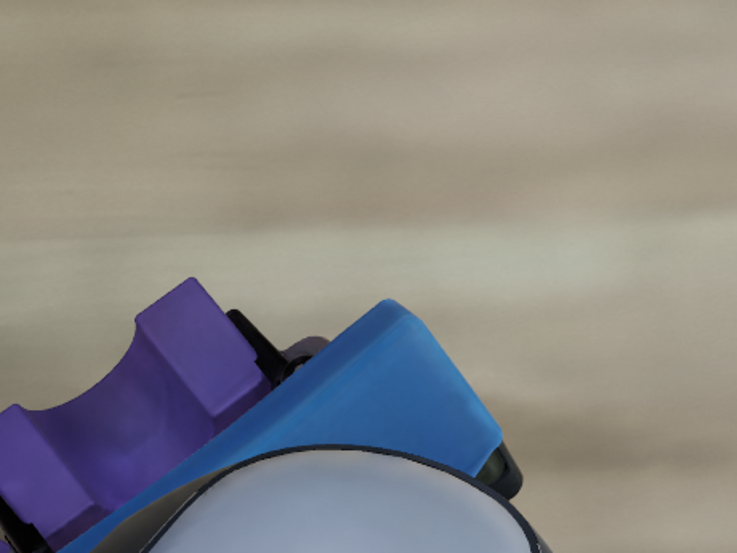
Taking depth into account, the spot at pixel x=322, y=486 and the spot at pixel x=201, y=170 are 17 inches apart.
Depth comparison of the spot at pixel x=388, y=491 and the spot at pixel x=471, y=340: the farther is the spot at pixel x=471, y=340.
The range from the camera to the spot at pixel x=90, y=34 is 44 inches.
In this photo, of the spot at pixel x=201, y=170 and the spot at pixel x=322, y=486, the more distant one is the spot at pixel x=201, y=170.
